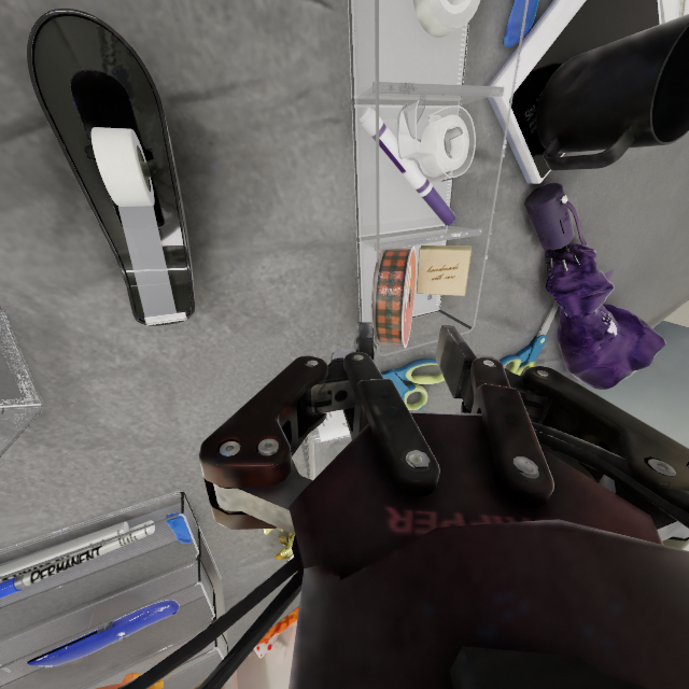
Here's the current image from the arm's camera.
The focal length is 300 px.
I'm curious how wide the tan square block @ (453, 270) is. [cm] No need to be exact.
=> 5 centimeters
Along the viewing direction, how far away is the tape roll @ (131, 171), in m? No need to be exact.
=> 0.17 meters
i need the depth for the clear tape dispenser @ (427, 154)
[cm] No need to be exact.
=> 27 centimeters
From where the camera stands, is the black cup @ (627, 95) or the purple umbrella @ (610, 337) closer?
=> the black cup
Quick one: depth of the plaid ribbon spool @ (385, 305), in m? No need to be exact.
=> 0.26 meters
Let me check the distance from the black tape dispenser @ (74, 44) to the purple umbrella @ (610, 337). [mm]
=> 647 millimeters
